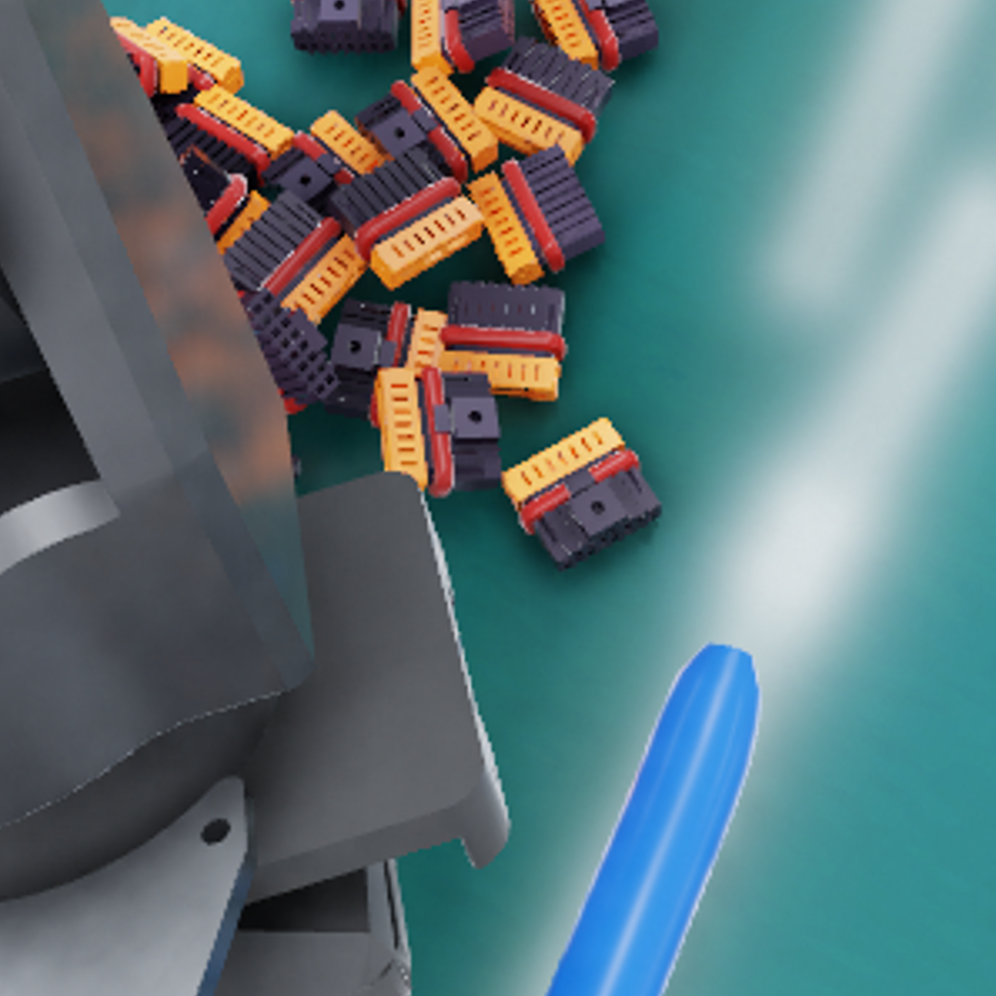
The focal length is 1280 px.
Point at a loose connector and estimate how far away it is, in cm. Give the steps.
Location: (462, 35)
Endpoints: (411, 35), (511, 6)
Apparent size = √((511 - 411)² + (35 - 6)²) = 104 px
Physical size ≈ 3.2 cm
Depth = focal length · physical size / apparent size = 1280 · 3.2 / 104 = 39.4 cm
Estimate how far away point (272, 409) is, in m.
0.159
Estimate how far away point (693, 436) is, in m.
0.362
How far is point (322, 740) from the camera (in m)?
0.155
